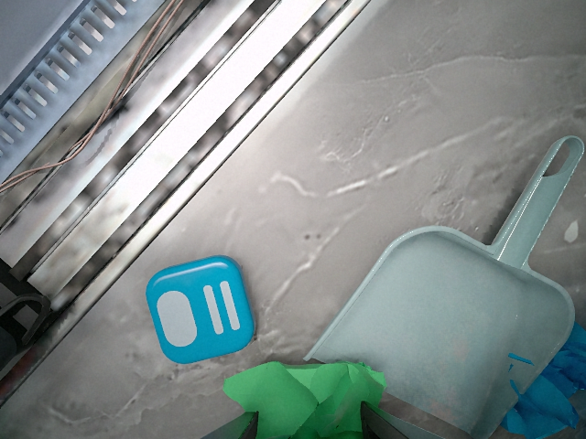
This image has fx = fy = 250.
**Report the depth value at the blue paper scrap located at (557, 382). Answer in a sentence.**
The depth is 160 millimeters.

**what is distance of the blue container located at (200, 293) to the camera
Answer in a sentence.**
The blue container located at (200, 293) sits about 149 millimeters away.

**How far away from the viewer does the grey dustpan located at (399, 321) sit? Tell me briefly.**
165 millimeters or so.

